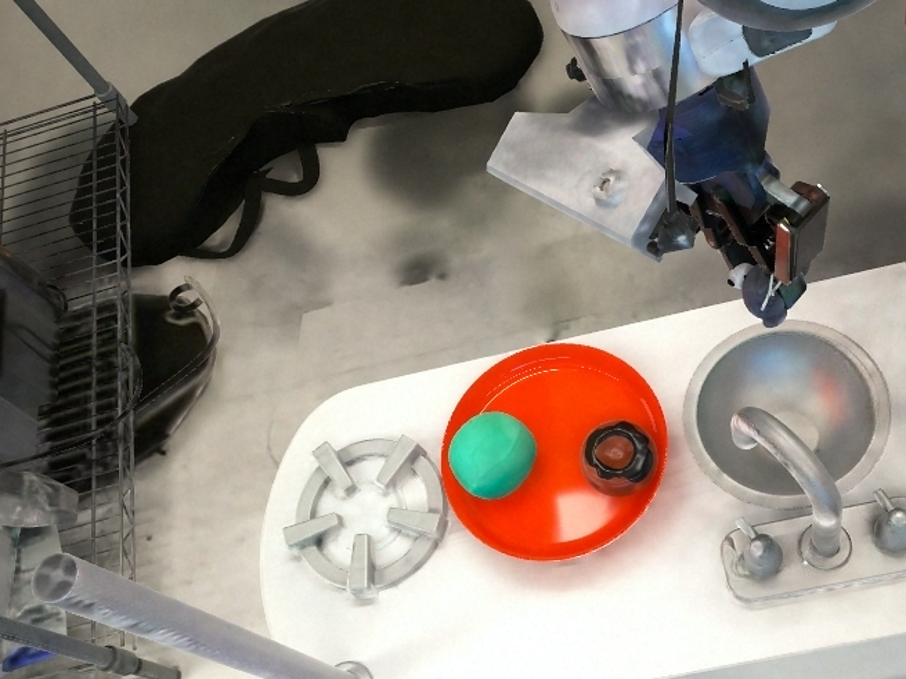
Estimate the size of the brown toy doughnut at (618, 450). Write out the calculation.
Actual span ≈ 5.8 cm
Edge pixels: (592, 485), (645, 431)
Span in the image = √((645 − 592)² + (485 − 431)²) = 76 px
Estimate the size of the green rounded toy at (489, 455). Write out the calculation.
Actual span ≈ 6.7 cm
Edge pixels: (461, 485), (522, 423)
Span in the image = √((522 − 461)² + (485 − 423)²) = 87 px
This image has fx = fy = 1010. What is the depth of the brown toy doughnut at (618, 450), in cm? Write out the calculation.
Depth = focal length × actual span ÷ span in the image = 1010 × 5.8 ÷ 76 = 77.1 cm
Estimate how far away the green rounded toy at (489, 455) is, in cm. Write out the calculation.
Depth = focal length × actual span ÷ span in the image = 1010 × 6.7 ÷ 87 = 77.8 cm
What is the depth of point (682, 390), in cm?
83.9
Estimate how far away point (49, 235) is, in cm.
165.1
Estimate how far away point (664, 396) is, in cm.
84.1
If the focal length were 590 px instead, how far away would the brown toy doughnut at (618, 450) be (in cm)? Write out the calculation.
Depth = focal length × actual span ÷ span in the image = 590 × 5.8 ÷ 76 = 45.0 cm
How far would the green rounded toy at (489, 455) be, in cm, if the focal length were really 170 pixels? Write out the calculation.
Depth = focal length × actual span ÷ span in the image = 170 × 6.7 ÷ 87 = 13.1 cm
